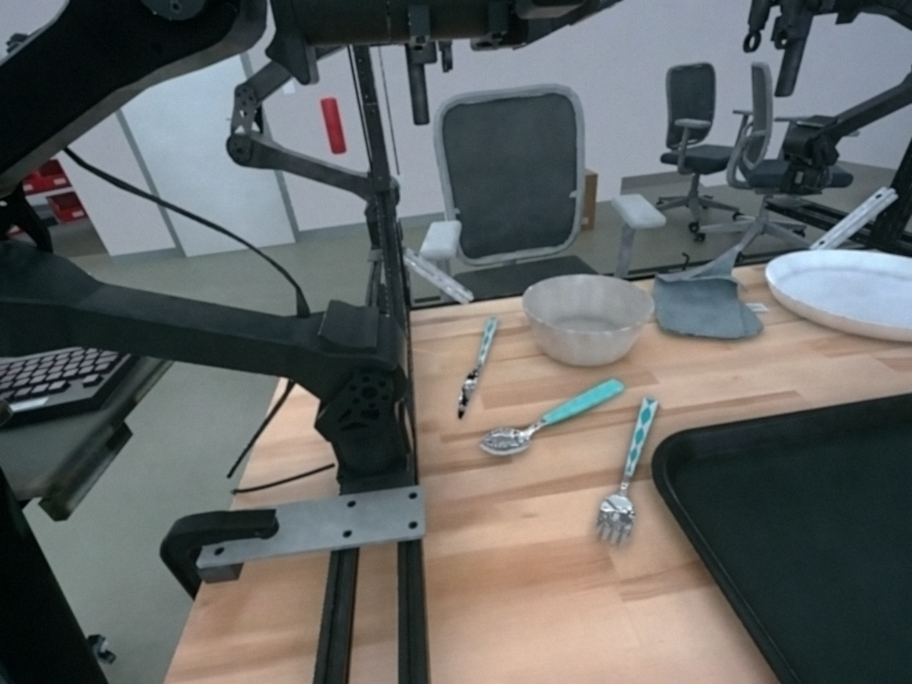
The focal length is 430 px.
I'd like to know which is nearer the camera: the beige bowl or the white plate at pixel column 873, row 299.
A) the beige bowl
B) the white plate
A
Give me the width of the beige bowl, please.
A) 14.3 centimetres
B) 29.4 centimetres
C) 7.0 centimetres
A
What's the depth to the knife?
A) 36.4 centimetres
B) 56.0 centimetres
B
Camera-to-fork range?
A) 38.2 centimetres
B) 90.6 centimetres
C) 139.6 centimetres
D) 58.9 centimetres
A
